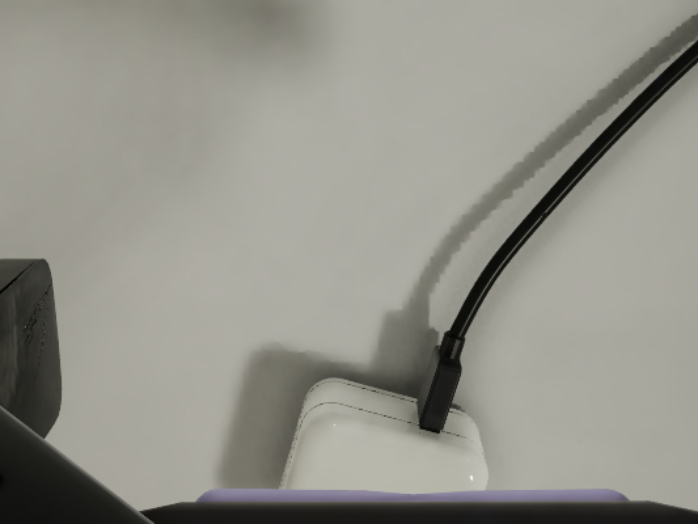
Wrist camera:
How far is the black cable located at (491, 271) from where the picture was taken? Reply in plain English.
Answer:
It's roughly 217 millimetres from the lens.
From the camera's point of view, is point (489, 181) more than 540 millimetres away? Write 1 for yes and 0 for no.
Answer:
0
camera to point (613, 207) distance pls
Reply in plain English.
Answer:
The camera is 227 millimetres from point (613, 207).
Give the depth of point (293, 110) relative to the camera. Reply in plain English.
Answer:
Estimated at 223 millimetres.
